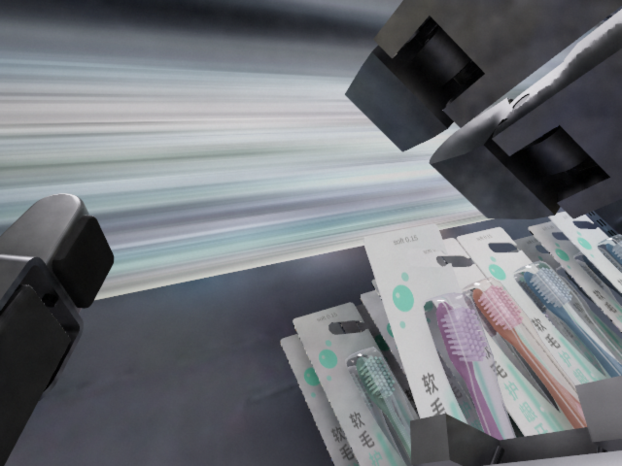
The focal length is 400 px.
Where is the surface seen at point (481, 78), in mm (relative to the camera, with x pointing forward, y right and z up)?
(73, 31, 28)

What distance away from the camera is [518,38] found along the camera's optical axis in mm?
66

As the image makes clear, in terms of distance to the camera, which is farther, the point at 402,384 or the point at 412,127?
the point at 402,384

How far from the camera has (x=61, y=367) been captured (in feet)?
0.38

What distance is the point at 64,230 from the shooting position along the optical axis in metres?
0.11

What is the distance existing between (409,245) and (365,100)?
117 mm

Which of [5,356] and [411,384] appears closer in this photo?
[5,356]

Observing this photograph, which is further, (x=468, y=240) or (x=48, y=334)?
(x=468, y=240)

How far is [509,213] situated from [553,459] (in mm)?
80

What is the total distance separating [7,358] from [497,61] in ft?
0.39

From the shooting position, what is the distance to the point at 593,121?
0.07 metres

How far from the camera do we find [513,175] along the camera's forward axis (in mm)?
87

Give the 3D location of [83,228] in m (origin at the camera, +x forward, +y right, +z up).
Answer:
(0.116, -0.065, 0.001)

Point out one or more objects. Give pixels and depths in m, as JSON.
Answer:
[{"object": "purple toothbrush pack", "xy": [430, 310], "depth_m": 0.193}, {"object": "green toothbrush pack", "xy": [360, 364], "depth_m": 0.251}]

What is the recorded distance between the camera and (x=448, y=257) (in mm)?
293

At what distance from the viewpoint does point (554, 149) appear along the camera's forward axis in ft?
0.27

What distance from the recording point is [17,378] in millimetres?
97

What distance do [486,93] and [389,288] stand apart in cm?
12.8
